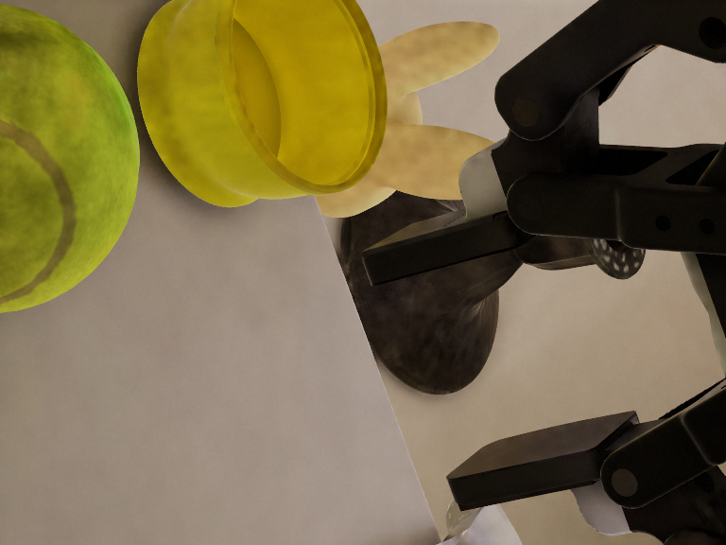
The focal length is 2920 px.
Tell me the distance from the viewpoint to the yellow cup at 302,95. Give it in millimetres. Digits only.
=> 721
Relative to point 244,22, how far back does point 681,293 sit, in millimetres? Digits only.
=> 561
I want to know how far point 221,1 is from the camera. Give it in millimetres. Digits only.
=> 674
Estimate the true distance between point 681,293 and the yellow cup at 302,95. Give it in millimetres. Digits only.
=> 581
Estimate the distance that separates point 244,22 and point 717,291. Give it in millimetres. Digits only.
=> 206
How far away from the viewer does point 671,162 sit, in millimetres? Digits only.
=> 561
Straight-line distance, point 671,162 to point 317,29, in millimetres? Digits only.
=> 174
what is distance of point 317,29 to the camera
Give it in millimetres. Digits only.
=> 715
